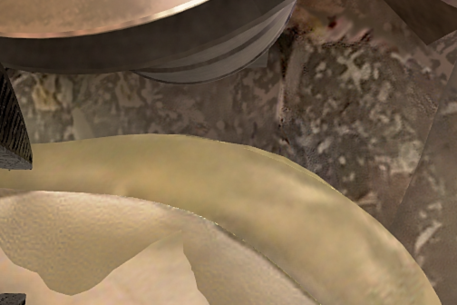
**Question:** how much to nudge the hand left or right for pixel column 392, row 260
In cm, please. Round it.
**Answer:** 15 cm right

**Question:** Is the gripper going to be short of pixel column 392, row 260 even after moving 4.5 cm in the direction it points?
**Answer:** No

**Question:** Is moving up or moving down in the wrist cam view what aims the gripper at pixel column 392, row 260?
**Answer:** Down

